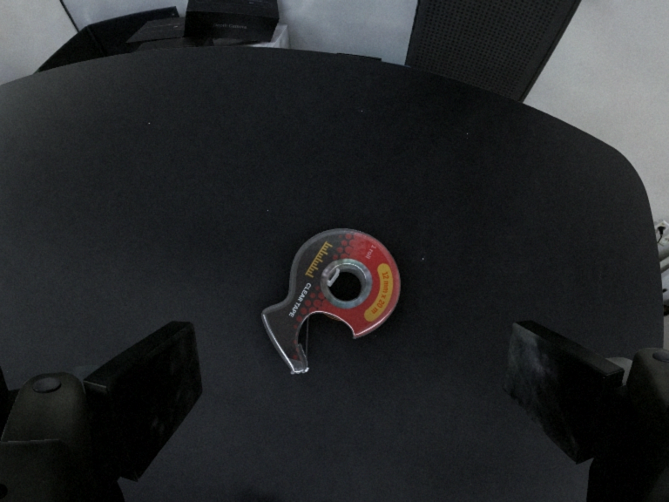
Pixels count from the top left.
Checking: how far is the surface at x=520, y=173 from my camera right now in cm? 22.6 cm.
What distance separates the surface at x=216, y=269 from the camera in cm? 19.8 cm.
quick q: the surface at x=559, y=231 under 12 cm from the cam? No.
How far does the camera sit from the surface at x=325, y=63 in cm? 26.9 cm.
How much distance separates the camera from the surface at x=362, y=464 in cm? 15.7 cm.
